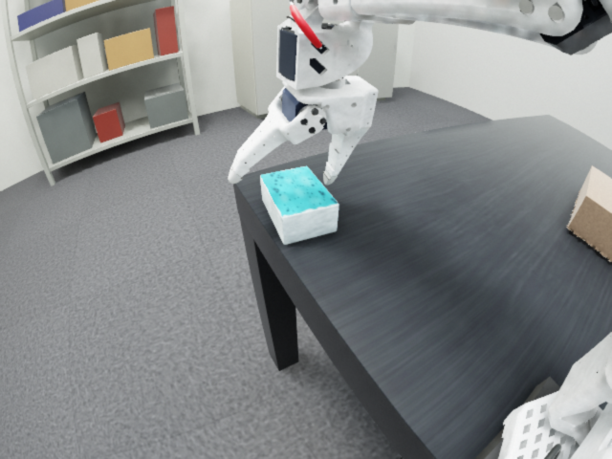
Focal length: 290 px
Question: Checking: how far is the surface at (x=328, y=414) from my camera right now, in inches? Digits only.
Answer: 19.9

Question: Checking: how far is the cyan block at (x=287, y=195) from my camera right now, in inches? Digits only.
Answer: 9.5

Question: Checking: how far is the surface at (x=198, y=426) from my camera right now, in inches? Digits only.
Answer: 18.6

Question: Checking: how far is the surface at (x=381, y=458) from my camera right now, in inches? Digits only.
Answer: 16.8

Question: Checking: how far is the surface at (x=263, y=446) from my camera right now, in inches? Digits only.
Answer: 17.8

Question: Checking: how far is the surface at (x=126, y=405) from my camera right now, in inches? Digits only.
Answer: 19.0

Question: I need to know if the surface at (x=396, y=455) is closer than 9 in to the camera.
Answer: no

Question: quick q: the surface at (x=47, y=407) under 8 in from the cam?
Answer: no

